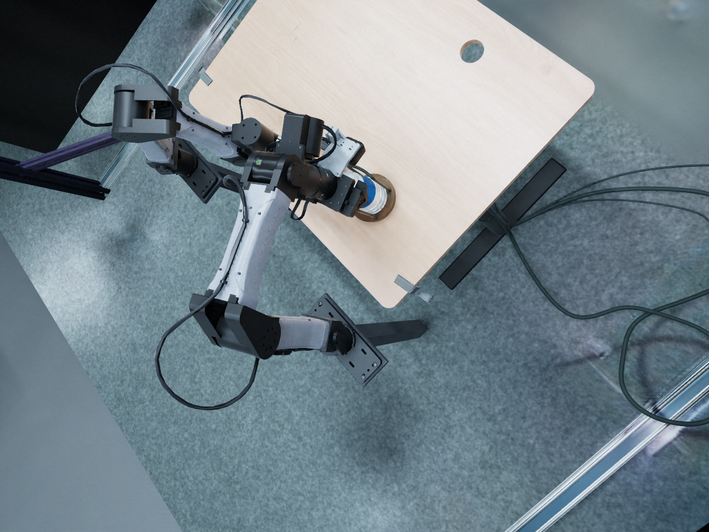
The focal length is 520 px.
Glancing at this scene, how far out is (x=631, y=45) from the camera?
4.934ft

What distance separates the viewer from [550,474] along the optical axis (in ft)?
4.971

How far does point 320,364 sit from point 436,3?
1.198 m

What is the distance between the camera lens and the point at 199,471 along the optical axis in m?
2.027

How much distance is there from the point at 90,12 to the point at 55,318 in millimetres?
1348

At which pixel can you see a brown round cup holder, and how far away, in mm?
(368, 218), 1141 mm

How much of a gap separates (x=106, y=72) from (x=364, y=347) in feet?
6.584

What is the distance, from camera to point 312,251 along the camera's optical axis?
1.887 m

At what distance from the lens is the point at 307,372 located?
1.863 meters

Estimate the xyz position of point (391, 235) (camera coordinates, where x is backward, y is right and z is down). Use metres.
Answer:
(-1.131, 0.080, -0.065)

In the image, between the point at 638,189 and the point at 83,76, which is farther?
the point at 83,76

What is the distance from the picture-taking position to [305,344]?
3.097 feet

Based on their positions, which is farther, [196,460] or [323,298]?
[196,460]

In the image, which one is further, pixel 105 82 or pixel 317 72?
pixel 105 82

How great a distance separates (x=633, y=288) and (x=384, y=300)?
0.790 metres

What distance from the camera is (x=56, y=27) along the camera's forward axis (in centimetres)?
210.6

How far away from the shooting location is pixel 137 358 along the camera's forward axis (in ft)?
7.204

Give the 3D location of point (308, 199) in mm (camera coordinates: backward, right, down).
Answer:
(-922, -81, -118)
